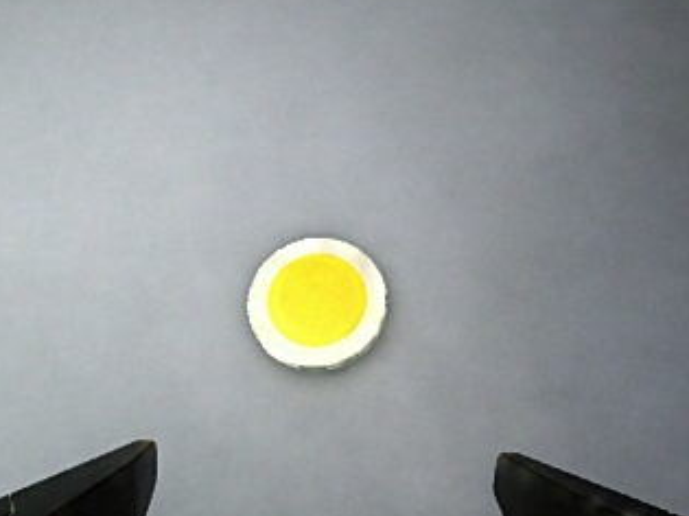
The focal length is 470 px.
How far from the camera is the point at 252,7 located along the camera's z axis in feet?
0.93

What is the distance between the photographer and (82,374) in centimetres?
18.8

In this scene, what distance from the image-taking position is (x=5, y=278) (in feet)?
0.69

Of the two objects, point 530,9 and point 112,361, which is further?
point 530,9

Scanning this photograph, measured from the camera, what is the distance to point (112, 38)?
0.28 meters

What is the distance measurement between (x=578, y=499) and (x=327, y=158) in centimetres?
18.3

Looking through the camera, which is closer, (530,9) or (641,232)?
(641,232)

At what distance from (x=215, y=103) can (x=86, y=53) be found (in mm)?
92

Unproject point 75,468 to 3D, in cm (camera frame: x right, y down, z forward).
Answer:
(-4.7, 3.7, 7.4)

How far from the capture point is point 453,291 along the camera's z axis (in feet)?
0.65

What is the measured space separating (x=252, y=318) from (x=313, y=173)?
0.08 metres

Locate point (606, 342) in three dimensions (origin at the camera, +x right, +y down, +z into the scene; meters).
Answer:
(0.099, 0.033, 0.185)

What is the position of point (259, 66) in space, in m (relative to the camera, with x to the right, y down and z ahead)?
(-0.046, -0.099, 0.262)

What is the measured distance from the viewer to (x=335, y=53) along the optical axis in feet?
0.86

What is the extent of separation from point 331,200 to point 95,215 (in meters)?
0.12

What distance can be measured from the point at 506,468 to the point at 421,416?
0.248 feet

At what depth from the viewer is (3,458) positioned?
0.17 m

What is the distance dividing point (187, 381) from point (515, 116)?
191mm

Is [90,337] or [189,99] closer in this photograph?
[90,337]

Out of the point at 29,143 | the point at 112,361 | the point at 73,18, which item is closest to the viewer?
the point at 112,361

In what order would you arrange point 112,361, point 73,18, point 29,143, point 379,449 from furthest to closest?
point 73,18 > point 29,143 > point 112,361 > point 379,449

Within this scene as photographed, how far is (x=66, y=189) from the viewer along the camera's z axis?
0.23 m

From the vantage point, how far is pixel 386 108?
243 mm
